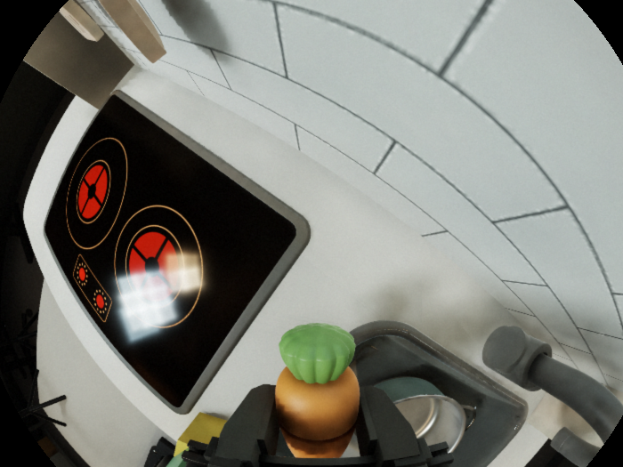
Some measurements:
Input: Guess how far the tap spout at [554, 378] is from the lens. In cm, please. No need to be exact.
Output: 7 cm
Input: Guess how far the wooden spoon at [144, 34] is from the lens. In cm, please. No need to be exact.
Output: 5 cm
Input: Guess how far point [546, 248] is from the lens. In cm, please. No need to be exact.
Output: 6 cm
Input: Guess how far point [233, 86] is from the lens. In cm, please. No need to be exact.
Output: 12 cm
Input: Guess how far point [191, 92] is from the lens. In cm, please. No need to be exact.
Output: 16 cm
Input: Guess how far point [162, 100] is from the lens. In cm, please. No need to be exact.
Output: 17 cm
